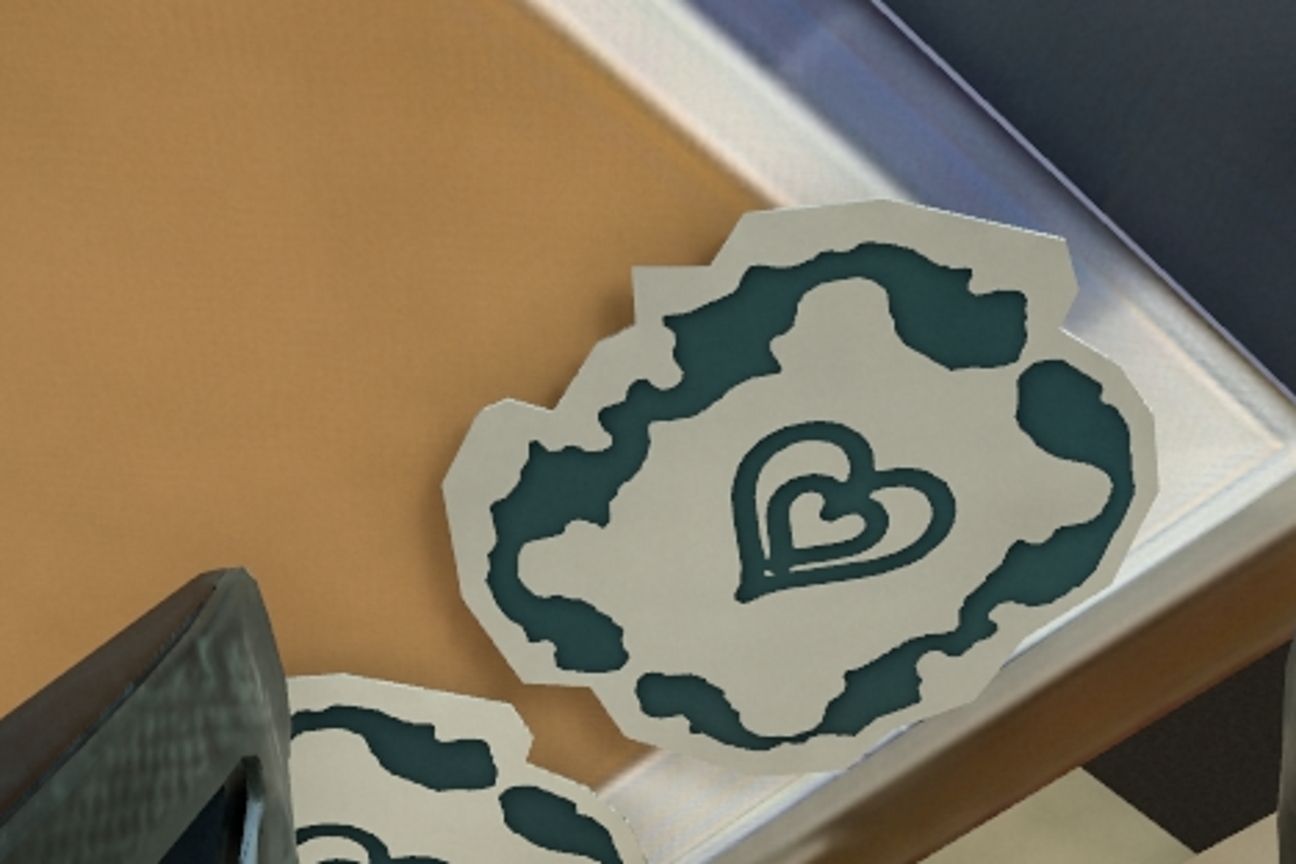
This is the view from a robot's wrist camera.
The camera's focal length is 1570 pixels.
The emblem tag at <890, 474>: how wide?
Answer:
about 59 mm
Let me know the depth of the emblem tag at <890, 474>.
Answer:
about 131 mm
